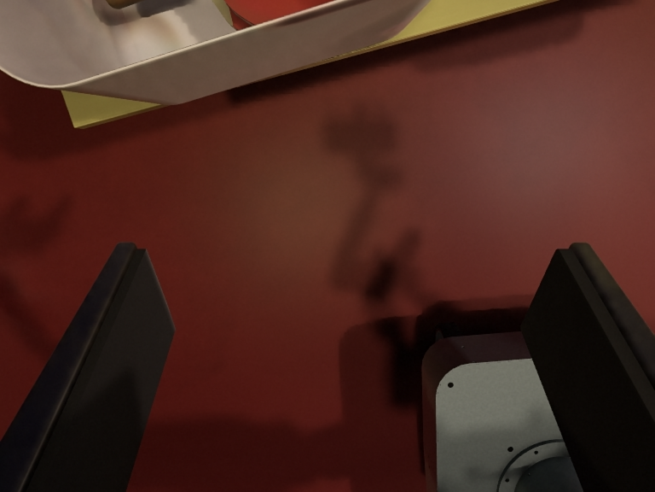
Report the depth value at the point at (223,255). 123.6 cm.
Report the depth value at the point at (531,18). 112.7 cm.
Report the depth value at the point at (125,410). 8.8 cm.
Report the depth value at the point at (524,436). 95.9 cm.
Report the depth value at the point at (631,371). 7.5 cm.
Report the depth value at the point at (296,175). 119.7 cm.
